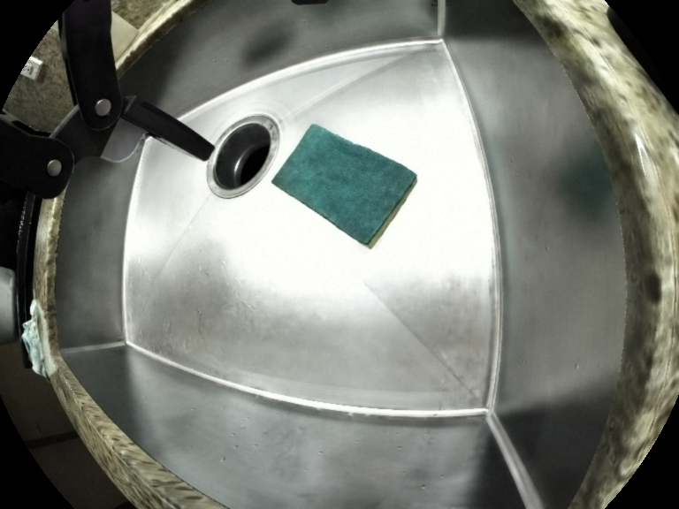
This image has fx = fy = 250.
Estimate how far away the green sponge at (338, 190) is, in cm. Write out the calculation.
Physical size ≈ 7.0 cm
Opposite edges: (321, 216), (368, 147)
Size in pixels = sqrt((368 - 321)^2 + (216 - 147)^2) = 83 px
Distance = focal length * physical size / size in pixels = 250 * 7.0 / 83 = 21.1 cm
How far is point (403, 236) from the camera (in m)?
0.201
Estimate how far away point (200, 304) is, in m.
0.262
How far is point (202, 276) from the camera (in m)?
0.267
